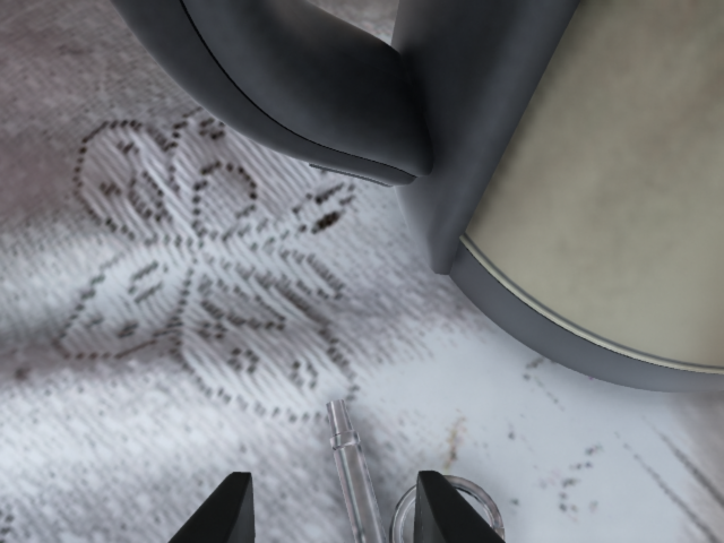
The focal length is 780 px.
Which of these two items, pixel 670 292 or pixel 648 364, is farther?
pixel 648 364

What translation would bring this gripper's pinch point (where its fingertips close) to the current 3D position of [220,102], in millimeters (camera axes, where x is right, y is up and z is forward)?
(-17, 59, 4)

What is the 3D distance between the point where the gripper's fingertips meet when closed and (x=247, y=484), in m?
0.016

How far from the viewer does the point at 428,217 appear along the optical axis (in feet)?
0.575

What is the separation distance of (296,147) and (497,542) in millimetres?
76

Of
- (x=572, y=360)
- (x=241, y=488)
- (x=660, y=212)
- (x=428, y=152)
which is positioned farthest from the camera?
(x=572, y=360)

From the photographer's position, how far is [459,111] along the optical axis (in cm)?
13.9

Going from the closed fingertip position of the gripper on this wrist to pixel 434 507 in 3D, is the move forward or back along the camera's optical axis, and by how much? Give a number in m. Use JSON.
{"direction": "back", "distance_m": 0.018}

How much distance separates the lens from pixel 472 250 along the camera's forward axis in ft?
0.587

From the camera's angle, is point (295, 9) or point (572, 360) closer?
point (295, 9)

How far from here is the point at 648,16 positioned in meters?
0.101

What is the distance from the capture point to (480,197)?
0.162m

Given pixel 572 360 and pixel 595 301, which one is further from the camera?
pixel 572 360

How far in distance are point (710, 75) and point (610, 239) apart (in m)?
0.044

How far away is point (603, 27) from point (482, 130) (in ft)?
0.108

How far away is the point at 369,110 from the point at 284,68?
26mm

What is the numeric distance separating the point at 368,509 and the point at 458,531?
0.096 metres

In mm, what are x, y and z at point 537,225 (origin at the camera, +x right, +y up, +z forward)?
(34, 9, 152)

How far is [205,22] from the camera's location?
0.328 ft

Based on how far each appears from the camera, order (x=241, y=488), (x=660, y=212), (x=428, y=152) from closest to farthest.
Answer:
(x=241, y=488) < (x=660, y=212) < (x=428, y=152)

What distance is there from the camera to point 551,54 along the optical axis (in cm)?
11.9

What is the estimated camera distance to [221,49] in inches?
4.16

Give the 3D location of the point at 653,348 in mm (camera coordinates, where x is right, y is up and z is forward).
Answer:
(62, -17, 167)

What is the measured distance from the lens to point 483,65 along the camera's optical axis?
12.5 cm

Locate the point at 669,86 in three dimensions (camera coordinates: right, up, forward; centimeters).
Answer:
(4.2, 2.5, 10.6)

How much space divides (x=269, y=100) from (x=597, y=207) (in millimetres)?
59

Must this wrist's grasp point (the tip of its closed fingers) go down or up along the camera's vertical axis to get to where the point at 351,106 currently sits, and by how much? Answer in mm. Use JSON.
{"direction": "up", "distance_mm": 62}
